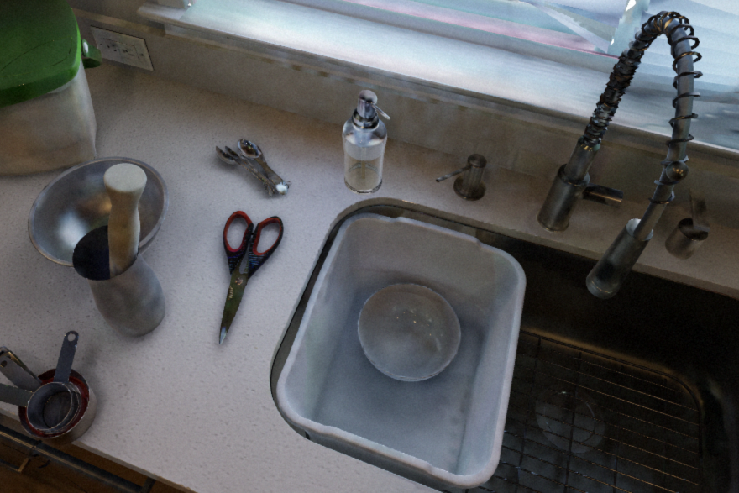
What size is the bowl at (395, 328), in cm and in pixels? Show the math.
True span ≈ 16.6 cm
Opposite edges: (386, 285), (432, 376)
Apparent span = sqrt((432 - 386)^2 + (376 - 285)^2) = 102 px
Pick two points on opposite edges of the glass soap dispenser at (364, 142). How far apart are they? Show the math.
True span ≈ 6.5 cm
Opposite edges: (342, 139), (385, 145)
Apparent span = sqrt((385 - 342)^2 + (145 - 139)^2) = 43 px
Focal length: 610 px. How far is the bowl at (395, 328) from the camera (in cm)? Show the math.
Distance = focal length * true span / apparent span = 610 * 16.6 / 102 = 99.3 cm
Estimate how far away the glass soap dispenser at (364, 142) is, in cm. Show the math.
Distance = focal length * true span / apparent span = 610 * 6.5 / 43 = 92.2 cm
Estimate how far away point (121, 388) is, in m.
0.80
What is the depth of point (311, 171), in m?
1.03
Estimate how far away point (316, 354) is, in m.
0.96
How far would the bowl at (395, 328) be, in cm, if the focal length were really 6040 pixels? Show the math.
Distance = focal length * true span / apparent span = 6040 * 16.6 / 102 = 983.0 cm
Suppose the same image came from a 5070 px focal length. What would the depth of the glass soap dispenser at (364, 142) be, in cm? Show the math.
Distance = focal length * true span / apparent span = 5070 * 6.5 / 43 = 766.4 cm
